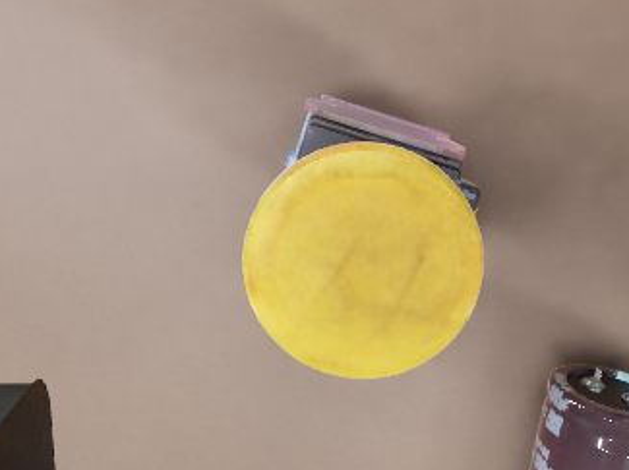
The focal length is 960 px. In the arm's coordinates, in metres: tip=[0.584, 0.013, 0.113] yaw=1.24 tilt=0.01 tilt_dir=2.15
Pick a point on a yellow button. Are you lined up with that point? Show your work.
Yellow button: at (355, 231)
Spot straight below the gripper: (377, 280)
Offset right in the picture ~ -0.004 m
Offset up in the picture ~ 0.007 m
Picture right, in the arm's axes = (cos(yaw), sin(yaw)) = (cos(1.24), sin(1.24)) = (0.325, 0.946)
Picture up, in the arm's axes = (-sin(yaw), cos(yaw)) = (-0.946, 0.325)
Move = offset right * picture right + offset up * picture up = -0.004 * (0.325, 0.946) + 0.007 * (-0.946, 0.325) = (-0.008, -0.002) m
New position = tip + move = (0.584, 0.013) + (-0.008, -0.002) = (0.576, 0.011) m
Distance to move = sqrt((-0.008)**2 + (-0.002)**2) = 0.008 m
Lined up (within 0.02 m)? 0.008 < 0.02, so yes
